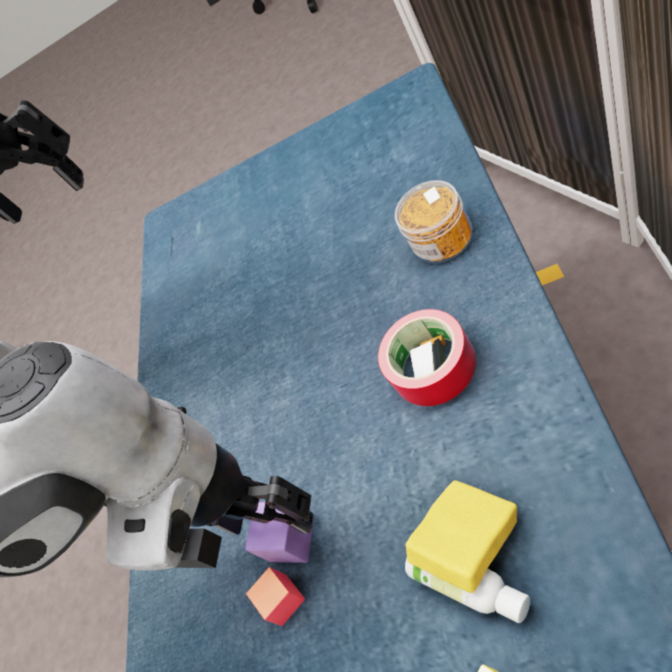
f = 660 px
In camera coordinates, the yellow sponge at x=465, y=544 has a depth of 0.58 meters.
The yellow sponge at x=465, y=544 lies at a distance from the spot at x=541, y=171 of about 1.27 meters.
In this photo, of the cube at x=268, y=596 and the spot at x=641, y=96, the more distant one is the spot at x=641, y=96.
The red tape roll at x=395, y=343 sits 0.76 meters from the camera.
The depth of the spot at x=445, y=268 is 0.83 meters.
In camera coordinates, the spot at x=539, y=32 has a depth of 1.23 meters.
